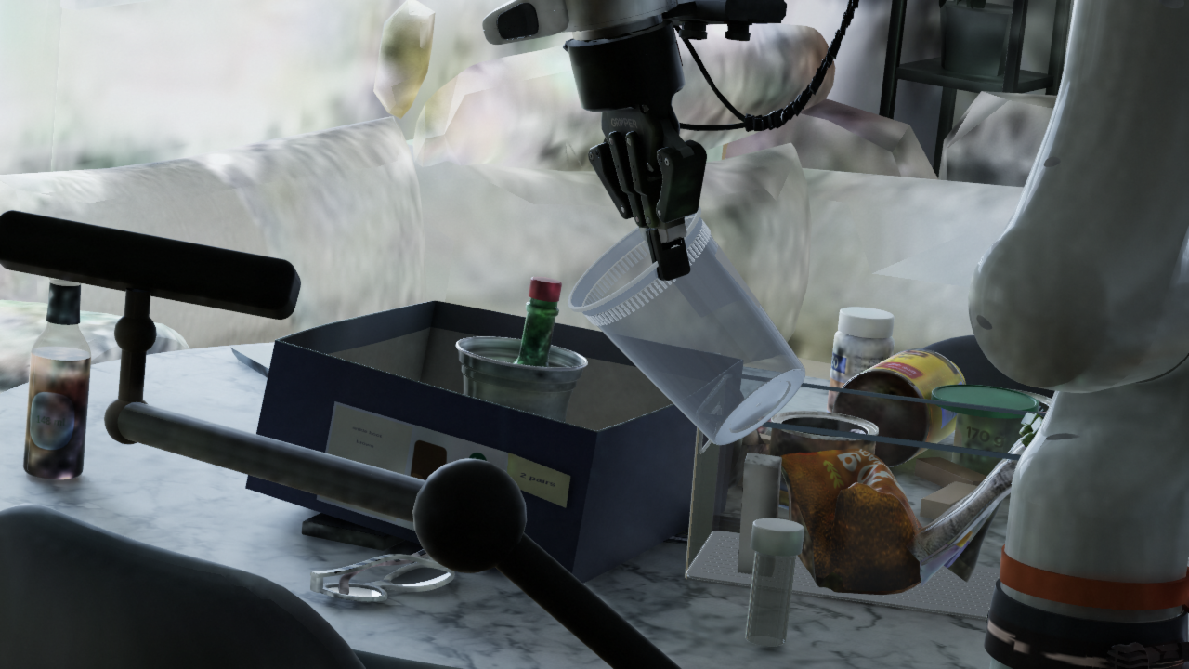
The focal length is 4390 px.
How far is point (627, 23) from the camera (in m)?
2.973
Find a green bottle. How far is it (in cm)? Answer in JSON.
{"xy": [542, 321], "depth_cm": 329.3}
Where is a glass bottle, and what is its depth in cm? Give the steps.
Pixel: (57, 414)
Edges: (28, 376), (90, 381)
Span in the image = √((90 − 28)² + (381 − 376)²) = 62 px
Real span ≈ 4.6 cm
Distance = focal length × real span / span in the image = 4390 × 4.6 / 62 = 325.7 cm
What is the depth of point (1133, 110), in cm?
254.6
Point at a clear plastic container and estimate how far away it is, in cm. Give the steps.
Pixel: (672, 332)
Edges: (637, 367), (751, 291)
Span in the image = √((751 − 637)² + (367 − 291)²) = 137 px
Real span ≈ 9.6 cm
Distance = focal length × real span / span in the image = 4390 × 9.6 / 137 = 307.6 cm
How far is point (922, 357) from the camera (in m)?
3.663
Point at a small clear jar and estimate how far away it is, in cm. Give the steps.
Pixel: (775, 574)
Edges: (764, 645), (775, 555)
Span in the image = √((775 − 764)² + (645 − 555)²) = 91 px
Real span ≈ 6.5 cm
Distance = focal length × real span / span in the image = 4390 × 6.5 / 91 = 313.6 cm
